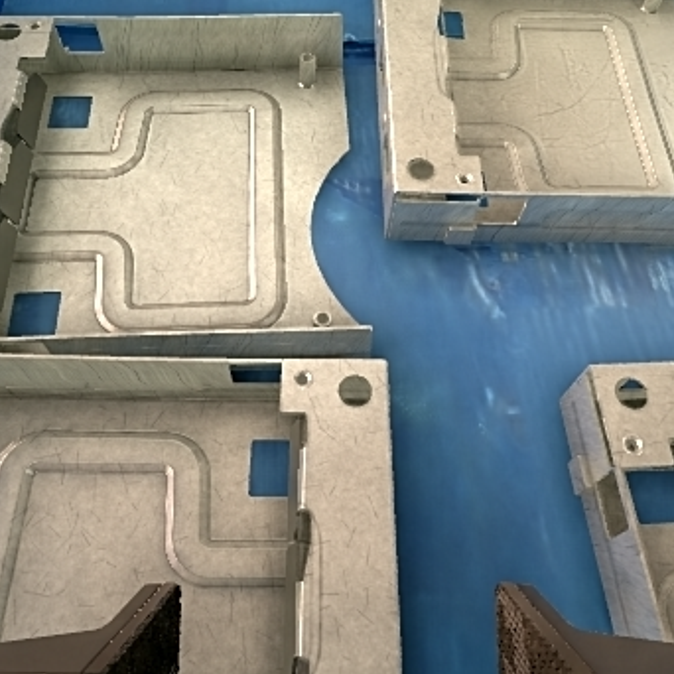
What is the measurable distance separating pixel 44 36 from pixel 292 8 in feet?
0.30

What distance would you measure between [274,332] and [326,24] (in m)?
0.11

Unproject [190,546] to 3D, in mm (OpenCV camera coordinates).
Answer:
(-34, 47, 162)

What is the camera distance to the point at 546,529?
0.17 m

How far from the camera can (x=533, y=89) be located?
234 millimetres

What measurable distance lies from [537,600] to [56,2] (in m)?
0.25

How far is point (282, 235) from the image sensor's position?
0.665 ft

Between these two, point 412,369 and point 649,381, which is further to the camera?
point 412,369

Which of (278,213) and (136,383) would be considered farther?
(278,213)

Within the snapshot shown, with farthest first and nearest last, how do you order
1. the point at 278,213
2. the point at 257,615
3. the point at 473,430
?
the point at 278,213, the point at 473,430, the point at 257,615

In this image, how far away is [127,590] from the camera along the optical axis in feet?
0.52

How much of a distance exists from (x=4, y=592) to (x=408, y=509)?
9.2 centimetres

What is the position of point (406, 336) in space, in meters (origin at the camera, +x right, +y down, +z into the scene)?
(0.019, -0.001, 0.192)

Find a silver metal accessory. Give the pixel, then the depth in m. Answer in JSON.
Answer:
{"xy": [558, 129], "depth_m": 0.226}

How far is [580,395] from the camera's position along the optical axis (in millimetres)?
170

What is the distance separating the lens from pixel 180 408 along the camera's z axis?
178mm

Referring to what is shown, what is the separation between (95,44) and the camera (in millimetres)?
244

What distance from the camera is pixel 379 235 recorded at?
0.21m
